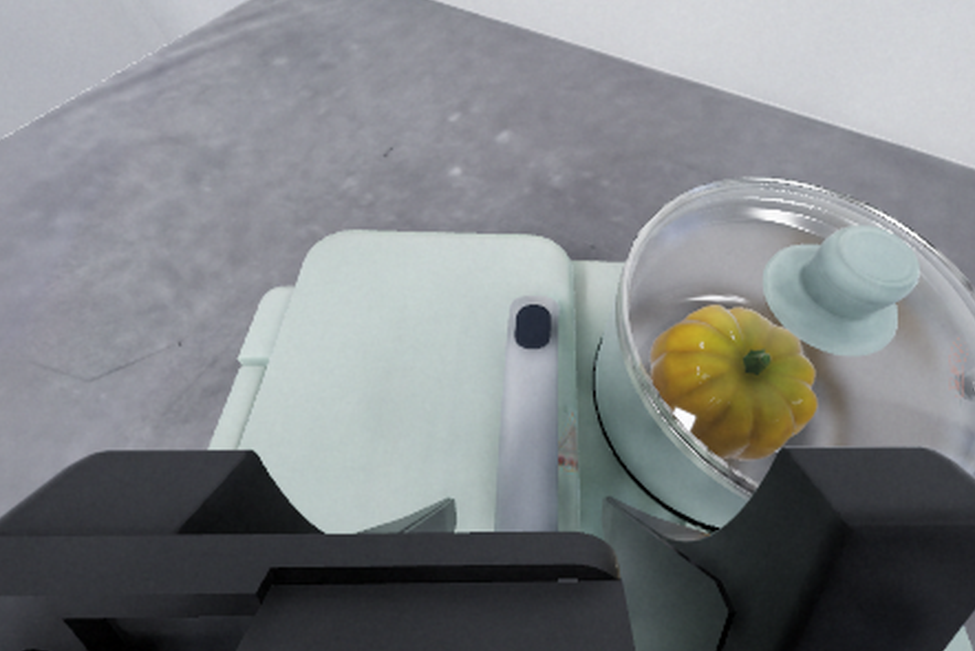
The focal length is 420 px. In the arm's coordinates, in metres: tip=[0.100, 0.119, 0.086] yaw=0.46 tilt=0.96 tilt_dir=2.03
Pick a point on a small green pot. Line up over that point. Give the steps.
Small green pot: pixel (673, 457)
Going straight down, the gripper lands at: (529, 507)
Gap right in the picture ≈ 0.057 m
Gap up in the picture ≈ 0.018 m
Picture right, in the arm's axes = (cos(yaw), sin(yaw)) = (cos(0.46), sin(0.46)) = (0.896, 0.444)
Picture up, in the arm's axes = (-sin(yaw), cos(yaw)) = (-0.444, 0.896)
Move = gap right × picture right + gap up × picture up = 0.057 × (0.896, 0.444) + 0.018 × (-0.444, 0.896) = (0.043, 0.041) m
New position = tip + move = (0.100, 0.119) + (0.043, 0.041) = (0.143, 0.160) m
Length of the move = √(0.043² + 0.041²) = 0.059 m
Lined up already (within 0.02 m)? 0.059 ≥ 0.02, so no
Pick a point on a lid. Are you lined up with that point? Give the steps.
Lid: pixel (790, 318)
Going straight down, the gripper lands at: (529, 507)
Gap right in the picture ≈ 0.096 m
Gap up in the picture ≈ 0.061 m
Picture right, in the arm's axes = (cos(yaw), sin(yaw)) = (cos(0.46), sin(0.46)) = (0.896, 0.444)
Picture up, in the arm's axes = (-sin(yaw), cos(yaw)) = (-0.444, 0.896)
Move = gap right × picture right + gap up × picture up = 0.096 × (0.896, 0.444) + 0.061 × (-0.444, 0.896) = (0.059, 0.097) m
New position = tip + move = (0.100, 0.119) + (0.059, 0.097) = (0.159, 0.216) m
Length of the move = √(0.059² + 0.097²) = 0.114 m
Lined up (within 0.02 m)? 0.114 ≥ 0.02, so no
